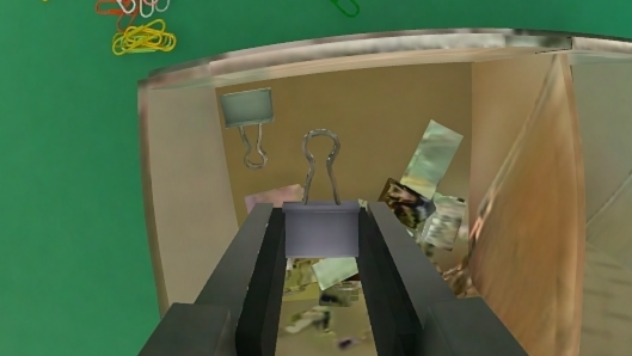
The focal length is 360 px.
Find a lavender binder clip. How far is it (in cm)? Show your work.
Position in the image: (316, 231)
Endpoints: (320, 129), (320, 258)
Apparent size = 258 - 129 = 129 px
Real size ≈ 2.7 cm
Depth = focal length * real size / apparent size = 360 * 2.7 / 129 = 7.5 cm
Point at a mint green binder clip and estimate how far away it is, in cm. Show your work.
Position in the image: (259, 99)
Endpoints: (244, 90), (256, 170)
Apparent size = sqrt((256 - 244)^2 + (170 - 90)^2) = 81 px
Real size ≈ 2.7 cm
Depth = focal length * real size / apparent size = 360 * 2.7 / 81 = 12.0 cm
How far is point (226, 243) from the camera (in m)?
0.115
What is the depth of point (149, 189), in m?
0.068
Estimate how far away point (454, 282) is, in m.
0.123
